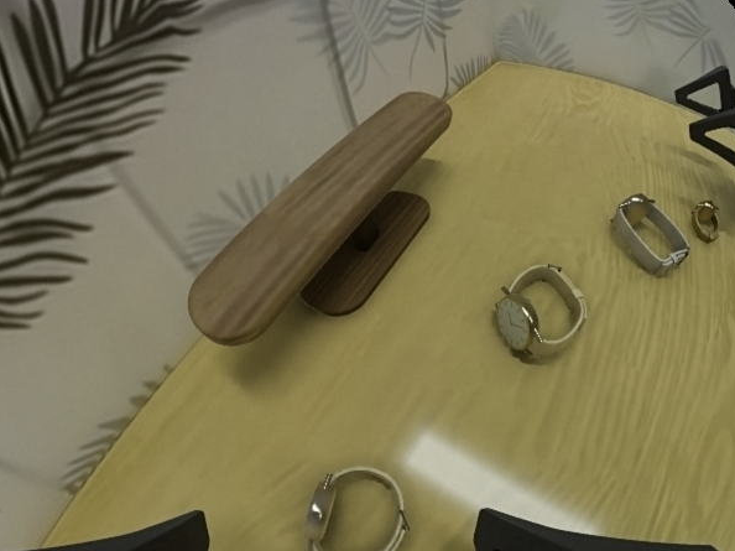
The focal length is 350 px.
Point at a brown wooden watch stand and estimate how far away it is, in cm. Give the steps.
Location: (368, 232)
Edge pixels: (290, 183), (382, 280)
Size in the image = √((382 - 290)² + (280 - 183)²) = 134 px
Actual size ≈ 8.9 cm
Depth = focal length × actual size / size in the image = 350 × 8.9 / 134 = 23.2 cm
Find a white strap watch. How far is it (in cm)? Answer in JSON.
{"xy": [635, 213], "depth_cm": 18.7}
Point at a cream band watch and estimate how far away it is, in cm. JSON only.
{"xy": [516, 316], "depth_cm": 17.1}
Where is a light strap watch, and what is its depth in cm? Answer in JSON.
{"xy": [312, 535], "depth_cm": 13.9}
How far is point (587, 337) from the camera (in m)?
0.174
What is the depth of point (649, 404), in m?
0.140
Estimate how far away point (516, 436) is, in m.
0.160
